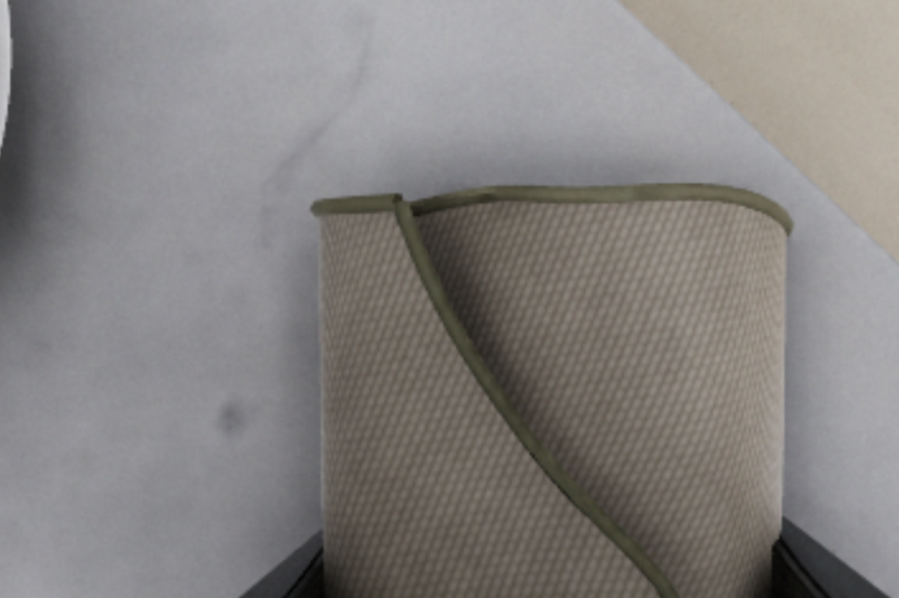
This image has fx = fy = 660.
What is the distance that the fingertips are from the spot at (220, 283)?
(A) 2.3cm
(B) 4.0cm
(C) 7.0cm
C
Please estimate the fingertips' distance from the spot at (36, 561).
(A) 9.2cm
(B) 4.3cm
A
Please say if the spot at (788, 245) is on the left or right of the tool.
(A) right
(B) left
A
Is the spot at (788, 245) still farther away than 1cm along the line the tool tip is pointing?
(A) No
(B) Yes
B
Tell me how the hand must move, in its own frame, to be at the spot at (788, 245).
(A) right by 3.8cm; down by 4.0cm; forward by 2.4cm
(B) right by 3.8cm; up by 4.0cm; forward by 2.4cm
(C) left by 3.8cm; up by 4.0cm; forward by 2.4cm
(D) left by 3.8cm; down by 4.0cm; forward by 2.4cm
B
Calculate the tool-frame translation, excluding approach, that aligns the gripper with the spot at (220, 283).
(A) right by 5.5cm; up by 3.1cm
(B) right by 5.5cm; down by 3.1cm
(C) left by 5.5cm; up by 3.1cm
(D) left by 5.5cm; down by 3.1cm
C
